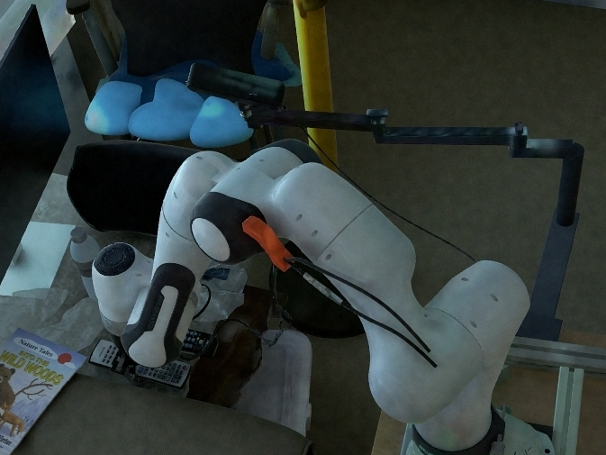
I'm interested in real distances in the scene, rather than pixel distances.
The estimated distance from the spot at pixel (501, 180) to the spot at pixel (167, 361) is 153 cm.
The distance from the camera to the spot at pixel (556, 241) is 197 cm.
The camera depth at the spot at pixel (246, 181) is 145 cm.
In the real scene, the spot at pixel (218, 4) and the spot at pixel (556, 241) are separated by 101 cm, point to point.
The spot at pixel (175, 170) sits 216 cm from the camera.
